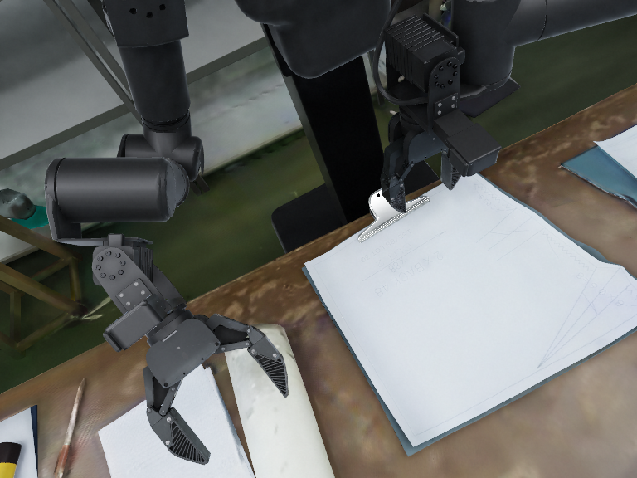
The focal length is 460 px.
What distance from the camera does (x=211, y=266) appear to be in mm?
1887

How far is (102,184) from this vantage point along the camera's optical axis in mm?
493

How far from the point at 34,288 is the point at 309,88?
4.678 feet

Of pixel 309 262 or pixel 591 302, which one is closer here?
pixel 591 302

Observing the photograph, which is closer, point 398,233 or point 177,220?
point 398,233

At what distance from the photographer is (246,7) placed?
588mm

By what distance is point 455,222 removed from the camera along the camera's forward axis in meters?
0.77

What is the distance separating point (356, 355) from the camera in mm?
690

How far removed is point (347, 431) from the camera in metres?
0.64

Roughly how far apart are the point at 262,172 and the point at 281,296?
1.39 metres

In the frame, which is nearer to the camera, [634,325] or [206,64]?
[634,325]

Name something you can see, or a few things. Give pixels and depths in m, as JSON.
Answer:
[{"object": "pen", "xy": [82, 387], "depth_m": 0.786}, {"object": "silver metal clip", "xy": [382, 212], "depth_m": 0.795}]

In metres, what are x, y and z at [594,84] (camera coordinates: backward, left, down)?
(-1.863, -1.122, -0.629)

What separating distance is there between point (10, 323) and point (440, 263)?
6.409 ft

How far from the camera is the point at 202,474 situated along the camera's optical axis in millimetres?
659

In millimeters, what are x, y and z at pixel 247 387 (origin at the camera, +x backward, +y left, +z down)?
(-618, 96, 200)

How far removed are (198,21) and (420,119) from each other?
5.303ft

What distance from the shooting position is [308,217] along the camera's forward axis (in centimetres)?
156.3
